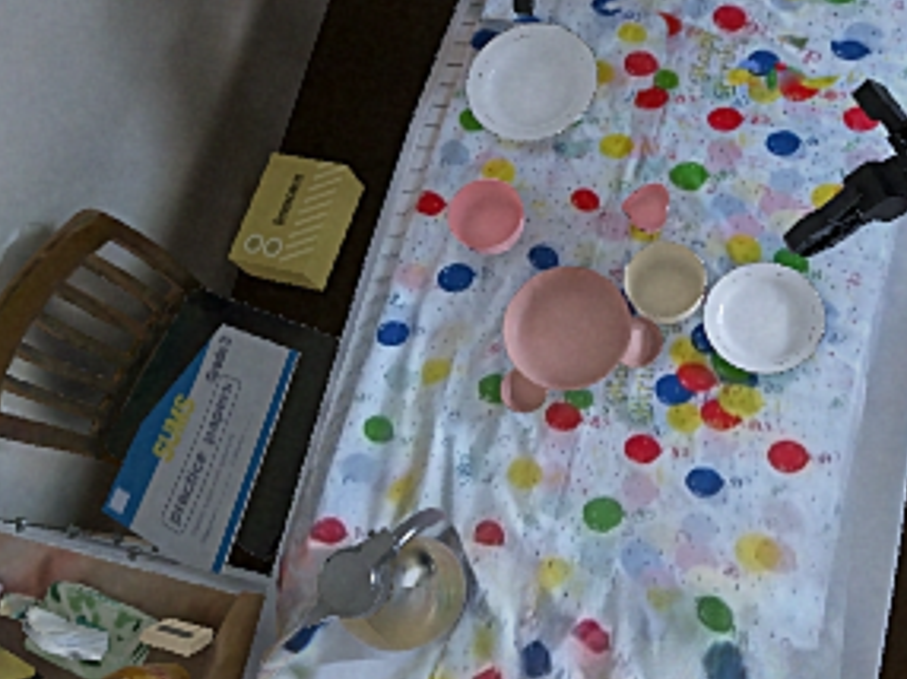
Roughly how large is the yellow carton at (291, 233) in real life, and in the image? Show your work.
Actual size ≈ 28.8 cm
Edge pixels: (273, 278), (320, 162)
Size in the image = √((320 - 273)² + (278 - 162)²) = 125 px
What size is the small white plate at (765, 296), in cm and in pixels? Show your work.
Actual size ≈ 15.0 cm
Edge pixels: (704, 318), (824, 318)
Size in the image = 824 - 704 = 120 px
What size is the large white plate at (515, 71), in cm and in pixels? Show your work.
Actual size ≈ 19.8 cm
Edge pixels: (472, 111), (592, 51)
Size in the image = √((592 - 472)² + (111 - 51)²) = 134 px
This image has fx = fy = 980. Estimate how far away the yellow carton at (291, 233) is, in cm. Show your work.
Distance = focal length × actual size / size in the image = 980 × 28.8 / 125 = 225.8 cm
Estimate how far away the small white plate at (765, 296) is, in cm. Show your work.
Distance = focal length × actual size / size in the image = 980 × 15.0 / 120 = 122.5 cm
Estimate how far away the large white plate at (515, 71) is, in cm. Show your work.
Distance = focal length × actual size / size in the image = 980 × 19.8 / 134 = 144.8 cm
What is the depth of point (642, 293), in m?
1.337
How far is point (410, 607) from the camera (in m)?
1.092
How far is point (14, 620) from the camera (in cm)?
138.2
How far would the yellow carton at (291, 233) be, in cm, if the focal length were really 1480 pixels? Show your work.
Distance = focal length × actual size / size in the image = 1480 × 28.8 / 125 = 341.0 cm
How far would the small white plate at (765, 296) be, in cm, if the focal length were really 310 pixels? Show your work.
Distance = focal length × actual size / size in the image = 310 × 15.0 / 120 = 38.8 cm
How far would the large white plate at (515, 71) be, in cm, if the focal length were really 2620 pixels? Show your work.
Distance = focal length × actual size / size in the image = 2620 × 19.8 / 134 = 387.1 cm
